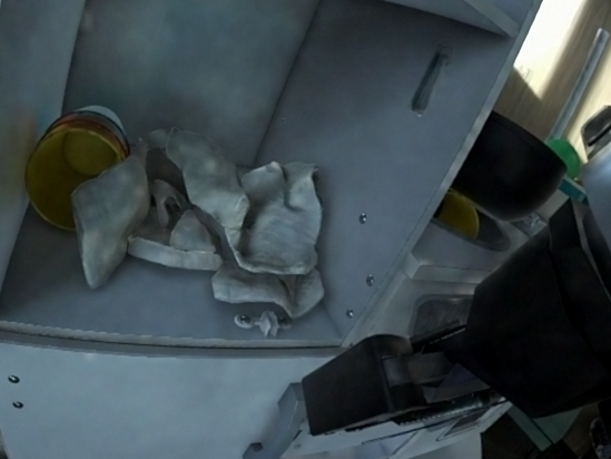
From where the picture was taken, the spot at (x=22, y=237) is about 9.4in away.
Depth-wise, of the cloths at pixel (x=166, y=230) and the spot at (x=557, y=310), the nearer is the spot at (x=557, y=310).
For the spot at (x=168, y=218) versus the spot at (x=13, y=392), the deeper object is the spot at (x=168, y=218).
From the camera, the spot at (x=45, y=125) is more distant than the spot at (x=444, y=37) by 1.6in.
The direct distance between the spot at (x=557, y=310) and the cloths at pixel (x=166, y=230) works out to 10.8in.
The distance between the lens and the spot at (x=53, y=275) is 9.0in.
